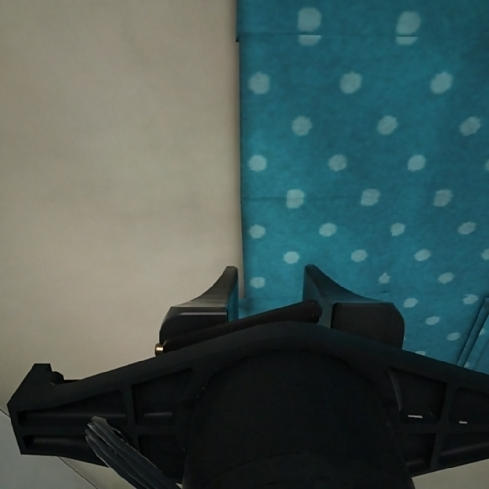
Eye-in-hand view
- distance from fingertips to the surface at x=169, y=163 (cm): 7.6
- Euclidean distance to the surface at x=203, y=230 from fingertips (cm): 4.6
- forward distance from the gripper tips along the gripper's axis to the surface at x=251, y=281 (cm): 2.7
